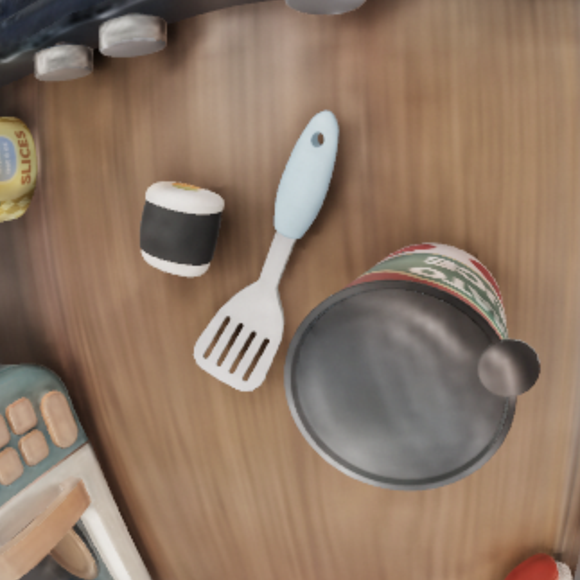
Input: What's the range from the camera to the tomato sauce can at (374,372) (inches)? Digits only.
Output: 4.9
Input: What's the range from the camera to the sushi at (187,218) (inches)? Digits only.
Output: 7.2
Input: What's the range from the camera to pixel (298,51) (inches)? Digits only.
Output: 7.1
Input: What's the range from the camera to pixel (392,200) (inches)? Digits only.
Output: 7.1
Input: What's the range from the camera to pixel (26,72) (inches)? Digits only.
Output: 9.1
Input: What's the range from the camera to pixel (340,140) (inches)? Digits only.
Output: 7.2
